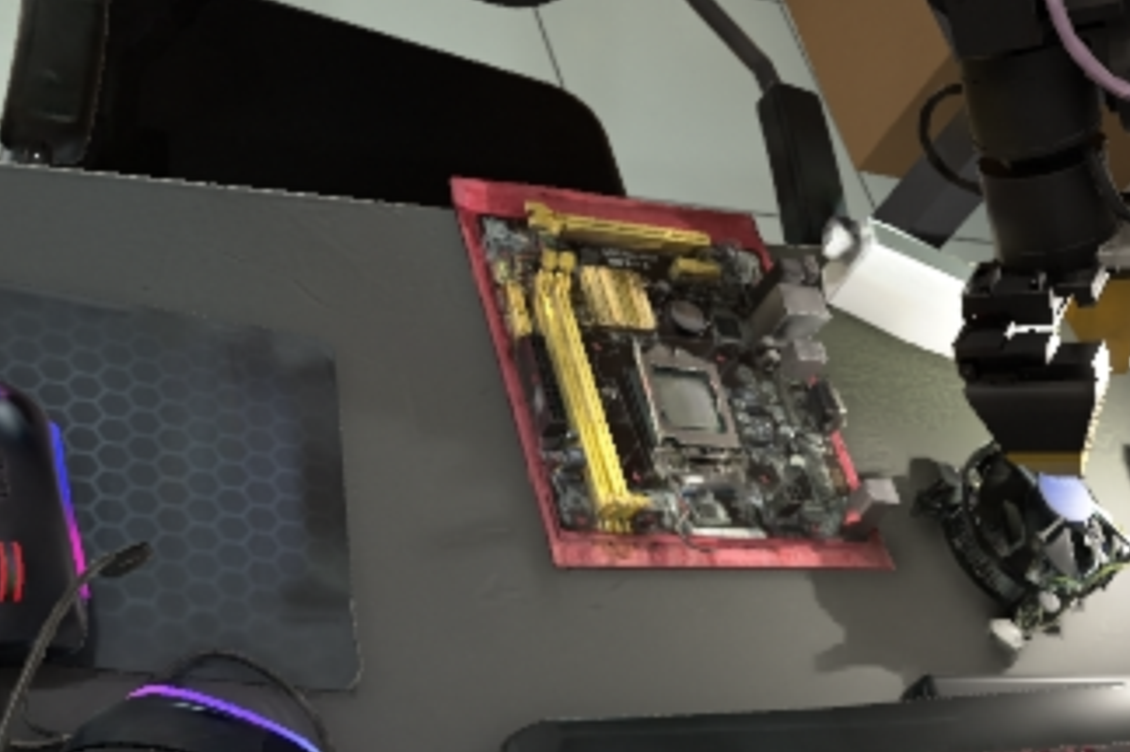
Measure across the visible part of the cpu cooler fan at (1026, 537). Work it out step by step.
Real size ≈ 8.9 cm
Endpoints: (969, 457), (1073, 604)
Size in pixels = √((1073 - 969)² + (604 - 457)²) = 180 px
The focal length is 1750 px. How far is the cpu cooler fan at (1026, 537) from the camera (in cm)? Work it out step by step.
Depth = focal length × real size / size in pixels = 1750 × 8.9 / 180 = 86.5 cm
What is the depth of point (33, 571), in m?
0.63
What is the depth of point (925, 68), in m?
2.34
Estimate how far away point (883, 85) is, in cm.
242.0
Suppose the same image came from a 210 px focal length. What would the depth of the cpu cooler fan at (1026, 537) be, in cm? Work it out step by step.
Depth = focal length × real size / size in pixels = 210 × 8.9 / 180 = 10.4 cm
